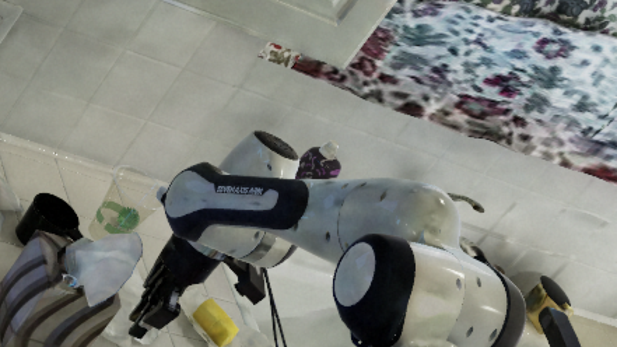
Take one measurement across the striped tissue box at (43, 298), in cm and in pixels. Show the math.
Actual size ≈ 15.4 cm
Endpoints: (7, 273), (97, 337)
Apparent size = √((97 - 7)² + (337 - 273)²) = 110 px
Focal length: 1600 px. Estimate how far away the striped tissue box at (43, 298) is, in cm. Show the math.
Distance = focal length · actual size / apparent size = 1600 · 15.4 / 110 = 224.0 cm
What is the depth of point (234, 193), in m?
1.912
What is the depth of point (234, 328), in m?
2.418
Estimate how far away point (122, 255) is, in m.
2.070
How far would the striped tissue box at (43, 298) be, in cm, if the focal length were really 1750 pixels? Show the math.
Distance = focal length · actual size / apparent size = 1750 · 15.4 / 110 = 245.0 cm
